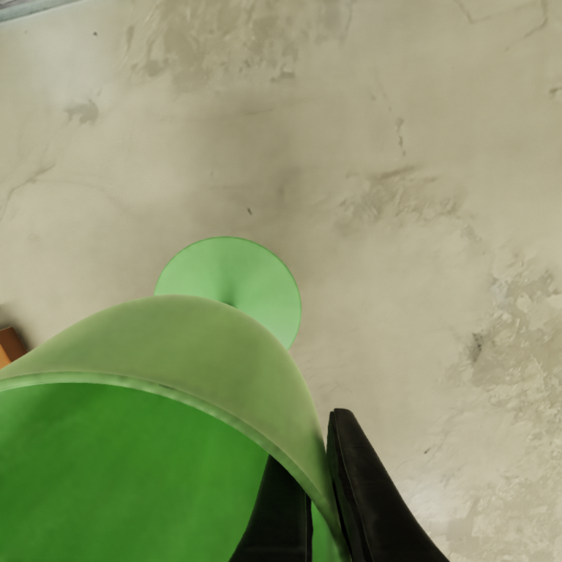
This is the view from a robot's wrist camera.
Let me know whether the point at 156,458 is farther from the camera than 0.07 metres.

yep

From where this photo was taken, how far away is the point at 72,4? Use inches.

11.9

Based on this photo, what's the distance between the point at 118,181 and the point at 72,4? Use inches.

4.6

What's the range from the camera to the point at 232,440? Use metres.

0.159

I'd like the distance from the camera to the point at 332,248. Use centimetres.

31.6

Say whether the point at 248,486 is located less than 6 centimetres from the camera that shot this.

nope

